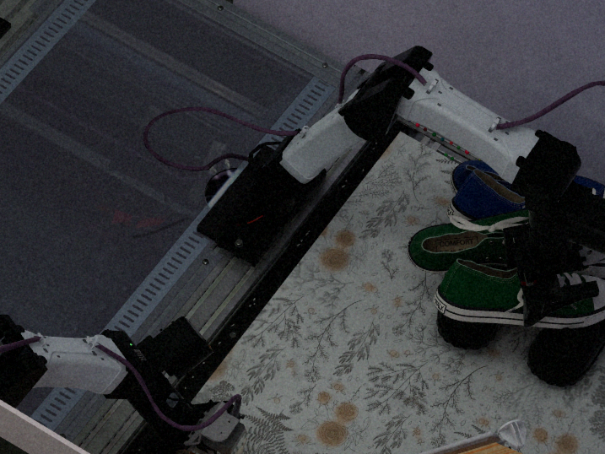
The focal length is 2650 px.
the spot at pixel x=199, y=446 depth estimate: 3.6 metres.
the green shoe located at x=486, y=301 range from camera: 3.6 metres.
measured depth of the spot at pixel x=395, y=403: 3.7 metres.
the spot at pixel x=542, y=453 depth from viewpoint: 3.7 metres.
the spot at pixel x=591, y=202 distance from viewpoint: 3.4 metres.
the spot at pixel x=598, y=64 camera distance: 3.7 metres.
